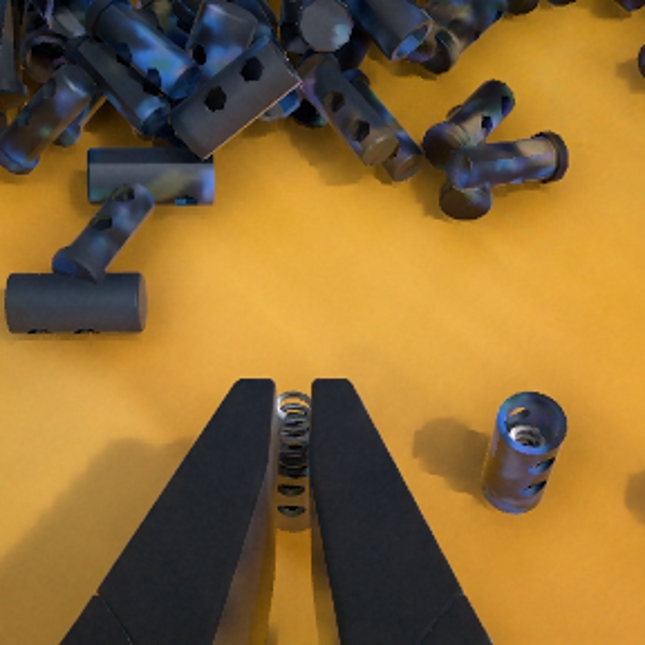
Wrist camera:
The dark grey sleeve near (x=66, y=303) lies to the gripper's left.
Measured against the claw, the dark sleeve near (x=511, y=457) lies right.
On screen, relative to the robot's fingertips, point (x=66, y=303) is higher.
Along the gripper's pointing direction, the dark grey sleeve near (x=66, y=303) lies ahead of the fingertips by 4 cm.
